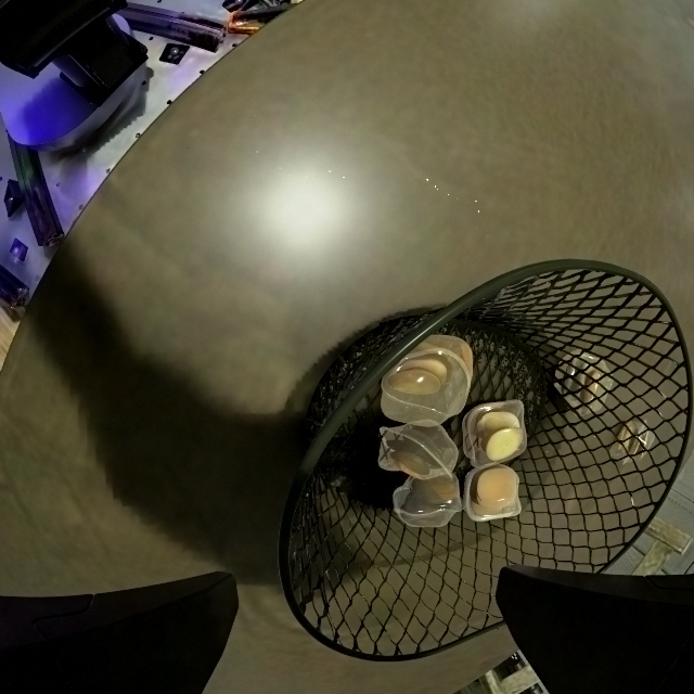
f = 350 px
What's the straight distance from the black basket @ (432, 323) over to the translucent food container @ (483, 485)? Round it.
Answer:
My estimate is 16 cm.
What's the straight distance from the surface at (153, 298) over to the surface at (480, 613)? Round it.
Answer:
My estimate is 39 cm.
What's the straight distance from the surface at (235, 25) over to the surface at (447, 108)? Round it.
Answer:
My estimate is 22 cm.
What's the straight distance from the surface at (230, 681) over to the surface at (493, 238)? Round it.
Answer:
My estimate is 47 cm.
in the picture how much farther away the translucent food container @ (483, 485) is than the black basket @ (432, 323)
Round it.
Answer:
Roughly 11 cm farther from the camera.
Distance of the surface at (447, 108) from the lens? Round it.
Answer:
It's roughly 17 cm from the lens.
Estimate how far from the lens the surface at (480, 613) is. Round it.
Answer:
Roughly 27 cm from the viewpoint.
